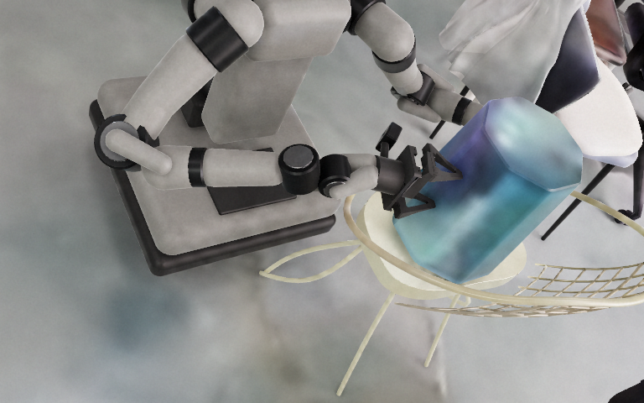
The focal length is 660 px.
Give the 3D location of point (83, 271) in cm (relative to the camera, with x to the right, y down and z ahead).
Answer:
(-53.2, 15.6, 147.1)

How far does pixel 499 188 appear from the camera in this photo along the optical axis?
41.10 inches

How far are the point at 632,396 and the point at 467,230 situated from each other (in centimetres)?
46.5

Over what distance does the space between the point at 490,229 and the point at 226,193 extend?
0.617 metres

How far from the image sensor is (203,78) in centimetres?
104.8

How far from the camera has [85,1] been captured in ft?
6.341

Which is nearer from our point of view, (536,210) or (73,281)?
(536,210)

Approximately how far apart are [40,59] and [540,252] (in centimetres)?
154.5

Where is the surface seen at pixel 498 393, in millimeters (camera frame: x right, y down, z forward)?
(452, 491, 1689)

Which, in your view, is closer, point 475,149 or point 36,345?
point 475,149

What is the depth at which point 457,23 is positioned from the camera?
1.577 m

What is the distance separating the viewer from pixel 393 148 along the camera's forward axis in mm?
2058

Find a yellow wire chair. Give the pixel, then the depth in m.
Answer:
(402,266), 0.987 m

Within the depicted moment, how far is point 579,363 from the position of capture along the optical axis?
1842mm

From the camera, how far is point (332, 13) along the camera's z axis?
1192 mm

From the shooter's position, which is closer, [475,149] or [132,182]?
[475,149]

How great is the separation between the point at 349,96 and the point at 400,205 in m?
1.065

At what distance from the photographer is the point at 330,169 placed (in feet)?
3.404

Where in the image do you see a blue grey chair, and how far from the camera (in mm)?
(583, 75), 1408 mm

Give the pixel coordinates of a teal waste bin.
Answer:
(497, 190)
